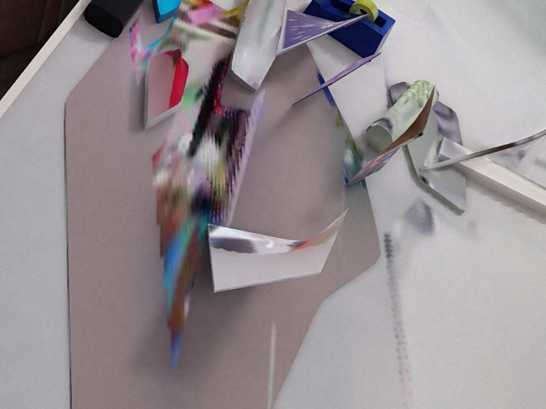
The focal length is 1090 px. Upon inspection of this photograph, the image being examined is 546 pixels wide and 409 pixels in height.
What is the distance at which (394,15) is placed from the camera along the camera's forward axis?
6.652 feet

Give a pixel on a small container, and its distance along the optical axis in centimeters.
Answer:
(160,100), 168.0 centimeters

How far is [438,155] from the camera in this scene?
1.841 meters

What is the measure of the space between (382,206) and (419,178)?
0.307ft

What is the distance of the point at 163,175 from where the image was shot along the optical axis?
163.8 centimetres

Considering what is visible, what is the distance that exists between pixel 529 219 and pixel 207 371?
2.222 ft

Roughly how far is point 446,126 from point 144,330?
700 mm

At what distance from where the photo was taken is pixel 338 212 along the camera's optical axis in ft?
5.643

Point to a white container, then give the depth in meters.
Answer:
[248, 262], 1.490 meters

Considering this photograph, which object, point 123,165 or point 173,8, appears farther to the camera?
point 173,8

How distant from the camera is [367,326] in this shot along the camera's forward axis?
5.351 feet

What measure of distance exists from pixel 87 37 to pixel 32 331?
534 mm

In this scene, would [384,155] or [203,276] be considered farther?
[384,155]

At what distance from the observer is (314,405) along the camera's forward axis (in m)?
1.529

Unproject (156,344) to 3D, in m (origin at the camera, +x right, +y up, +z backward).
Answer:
(-0.159, -0.191, -1.487)

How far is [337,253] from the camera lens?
1679 millimetres

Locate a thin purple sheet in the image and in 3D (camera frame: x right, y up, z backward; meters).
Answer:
(345, 72), at (0.115, 0.209, -1.724)

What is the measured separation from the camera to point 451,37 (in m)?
2.046

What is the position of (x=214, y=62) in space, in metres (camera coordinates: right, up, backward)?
(-0.097, 0.235, -1.789)
